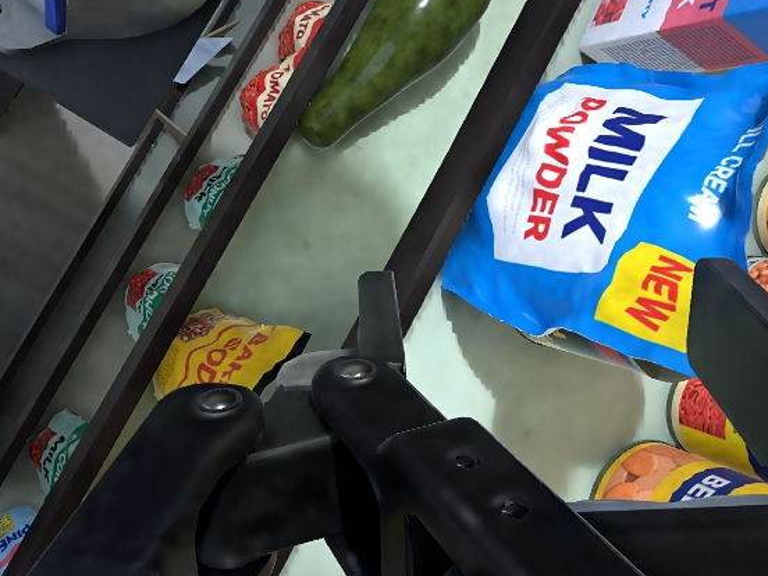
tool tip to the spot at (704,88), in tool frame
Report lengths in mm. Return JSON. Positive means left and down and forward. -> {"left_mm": -94, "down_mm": -7, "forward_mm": 172}
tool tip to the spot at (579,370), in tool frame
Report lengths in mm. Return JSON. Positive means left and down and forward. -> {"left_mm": -68, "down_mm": 132, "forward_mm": 212}
